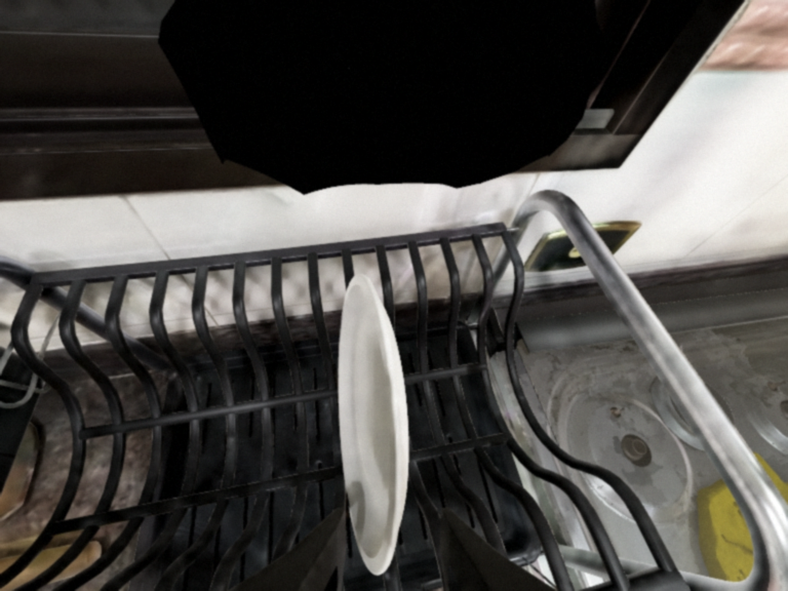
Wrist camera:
Operator: What's the remaining forward stroke to the black dish rack located at (225, 482) (cm)?
Robot: 14.3 cm
Operator: How far is the cream plate located at (361, 439) from my fingertips (cm)?
Robot: 13.4 cm
Operator: How far forward of the tool tip is the surface at (199, 419), along the tool axis (cm)?
Robot: 16.6 cm
Operator: Report the depth value at the surface at (384, 445). In cm, please.
Robot: 17.6 cm
